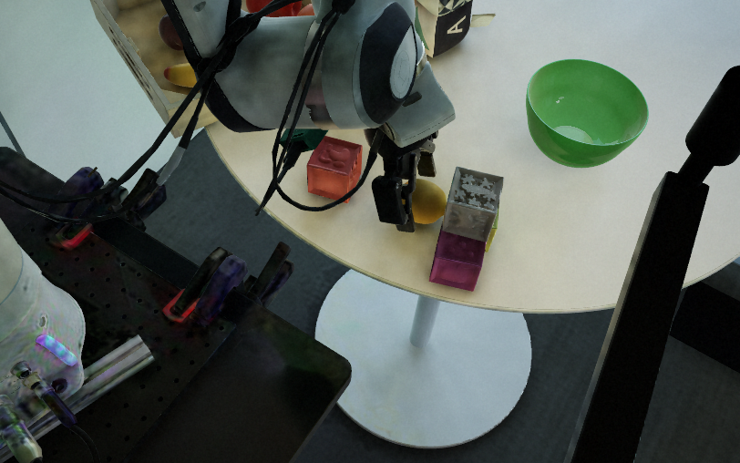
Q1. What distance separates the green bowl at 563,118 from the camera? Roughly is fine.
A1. 97 centimetres.

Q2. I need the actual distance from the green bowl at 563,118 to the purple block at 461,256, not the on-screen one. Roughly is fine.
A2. Approximately 31 centimetres.

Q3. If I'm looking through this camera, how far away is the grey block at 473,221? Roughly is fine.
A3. It's roughly 77 centimetres from the lens.

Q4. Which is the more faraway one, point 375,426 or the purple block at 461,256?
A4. Probably point 375,426.

